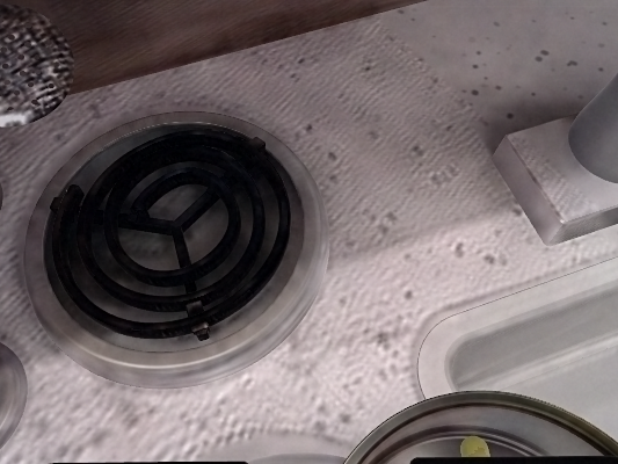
Question: How far does the camera sit from the point at (228,432)? Use inches. Write numbers in words.
Answer: Nine inches.

Question: What depth would a depth sensor at the camera report for the point at (116,383)? Use inches. Write numbers in words.
Answer: Nine inches.

Question: Does the point at (42,420) lie farther from the camera than the point at (489,107)? Write 1 for yes and 0 for no.
Answer: 0

Question: Guess how far the point at (350,211) is from the lens. Use inches. Write numbers in words.
Answer: Eleven inches.

Question: I'd like to know the distance between the point at (42,420) and the point at (228,432). Use inches. Write numbers in words.
Answer: Three inches.

Question: Checking: how far is the point at (284,231) from my camera right now? Use inches. Write numbers in words.
Answer: Ten inches.

Question: In this picture, how far from the camera is the point at (253,244)? Use inches. Write numbers in words.
Answer: Nine inches.

Question: How far off is the point at (116,383) from the point at (253,244)? Use inches. Write numbers in words.
Answer: Three inches.

